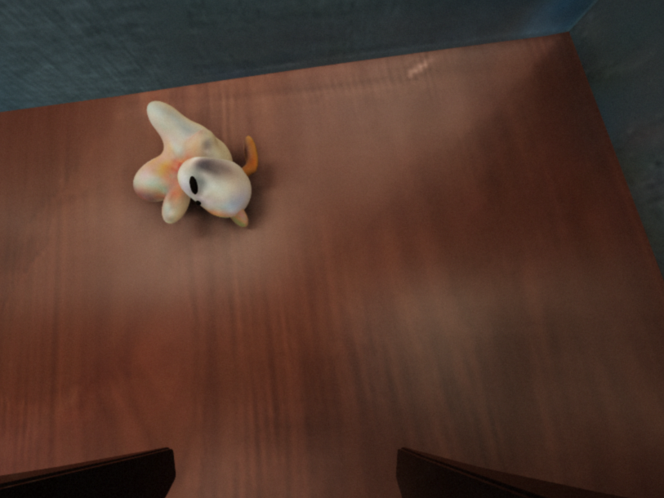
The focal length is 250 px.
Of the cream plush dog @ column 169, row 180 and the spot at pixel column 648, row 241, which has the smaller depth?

It looks like the cream plush dog @ column 169, row 180 is nearer.

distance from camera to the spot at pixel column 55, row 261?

About 13.3 cm from the camera.

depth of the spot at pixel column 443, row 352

Approximately 13.5 cm.

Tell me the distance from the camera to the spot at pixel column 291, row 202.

14.7 cm from the camera.

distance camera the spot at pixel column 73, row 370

I'd estimate 12.3 cm.

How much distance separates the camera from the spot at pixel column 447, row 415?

Looks like 13.0 cm.

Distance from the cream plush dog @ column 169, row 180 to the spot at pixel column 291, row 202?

Approximately 6.6 cm.

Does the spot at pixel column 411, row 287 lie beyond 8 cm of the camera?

yes

